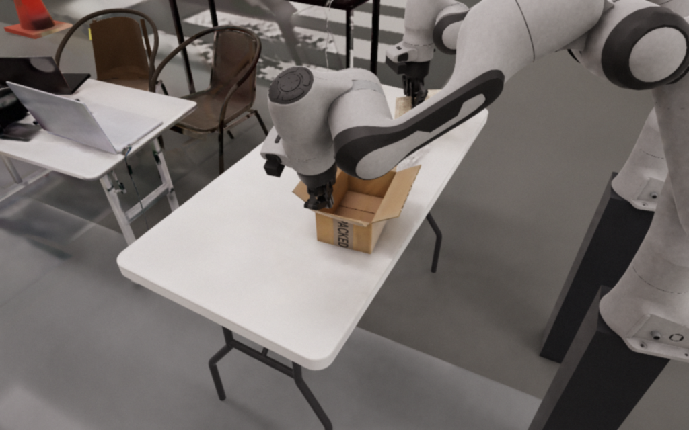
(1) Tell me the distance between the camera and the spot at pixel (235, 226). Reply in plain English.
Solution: Somewhere near 1.24 meters.
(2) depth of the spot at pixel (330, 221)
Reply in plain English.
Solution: 1.13 meters from the camera.
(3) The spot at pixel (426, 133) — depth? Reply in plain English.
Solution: About 0.67 meters from the camera.
